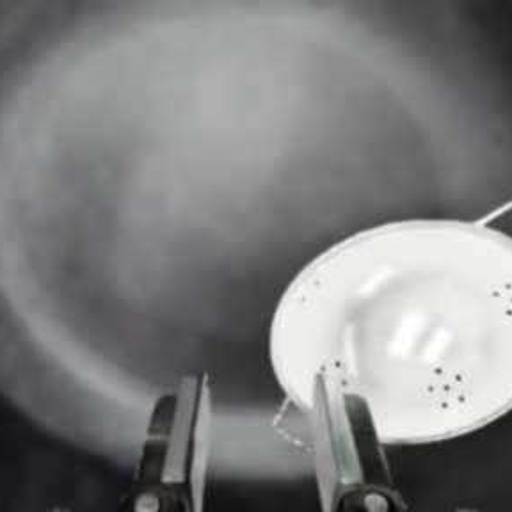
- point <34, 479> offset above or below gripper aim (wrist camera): Down by 7.3 cm.
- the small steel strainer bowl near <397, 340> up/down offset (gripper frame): Down by 2.7 cm.
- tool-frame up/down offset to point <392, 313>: Down by 1.6 cm.
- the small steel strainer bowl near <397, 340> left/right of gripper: Right.
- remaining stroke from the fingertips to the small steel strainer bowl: 6.1 cm.
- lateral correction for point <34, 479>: Left by 9.2 cm.
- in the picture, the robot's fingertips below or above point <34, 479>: Above.
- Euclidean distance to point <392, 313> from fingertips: 8.7 cm.
